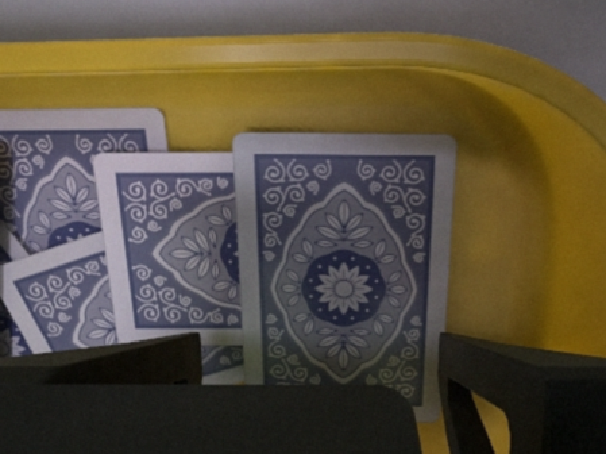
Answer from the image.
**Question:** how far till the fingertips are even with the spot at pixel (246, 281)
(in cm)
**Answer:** about 0.8 cm

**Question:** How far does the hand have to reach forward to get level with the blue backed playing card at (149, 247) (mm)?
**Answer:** about 10 mm

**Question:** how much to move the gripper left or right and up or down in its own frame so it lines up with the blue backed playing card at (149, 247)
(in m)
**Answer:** 0.047 m to the left, 0.027 m up

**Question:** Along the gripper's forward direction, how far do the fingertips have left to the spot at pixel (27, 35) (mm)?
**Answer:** about 16 mm

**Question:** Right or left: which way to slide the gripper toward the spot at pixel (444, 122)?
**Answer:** right

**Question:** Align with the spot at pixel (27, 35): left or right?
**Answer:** left

